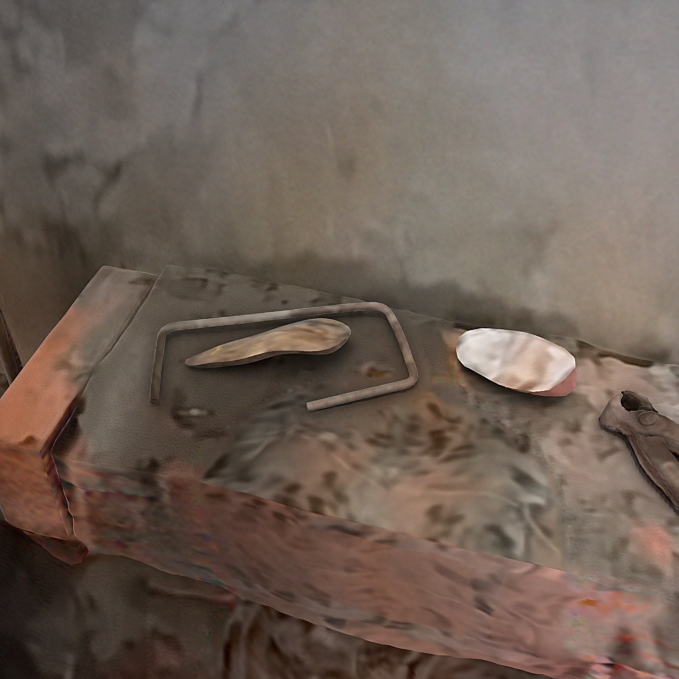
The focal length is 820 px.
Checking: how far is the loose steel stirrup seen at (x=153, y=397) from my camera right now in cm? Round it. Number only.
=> 46
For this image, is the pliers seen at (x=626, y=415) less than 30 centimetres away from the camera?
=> no
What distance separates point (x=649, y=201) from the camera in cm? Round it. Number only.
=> 44
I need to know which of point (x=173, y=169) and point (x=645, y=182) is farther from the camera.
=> point (x=173, y=169)
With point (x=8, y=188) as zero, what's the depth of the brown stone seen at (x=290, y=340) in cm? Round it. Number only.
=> -8
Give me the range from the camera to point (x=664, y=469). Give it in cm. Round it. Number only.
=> 43
